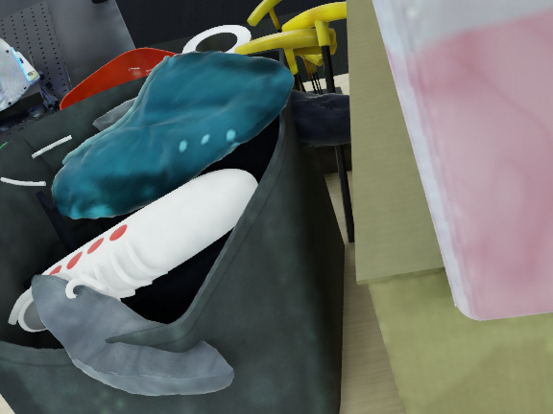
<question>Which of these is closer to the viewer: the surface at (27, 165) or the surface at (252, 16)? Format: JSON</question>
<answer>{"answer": "surface at (27, 165)"}</answer>
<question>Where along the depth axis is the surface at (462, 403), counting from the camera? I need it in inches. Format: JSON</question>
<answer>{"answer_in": 29.1}</answer>
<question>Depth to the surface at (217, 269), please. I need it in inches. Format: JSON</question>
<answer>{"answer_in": 28.8}</answer>
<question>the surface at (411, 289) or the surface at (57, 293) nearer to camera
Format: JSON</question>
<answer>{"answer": "surface at (411, 289)"}</answer>
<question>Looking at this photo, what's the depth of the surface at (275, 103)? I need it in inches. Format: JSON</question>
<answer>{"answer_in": 32.4}</answer>
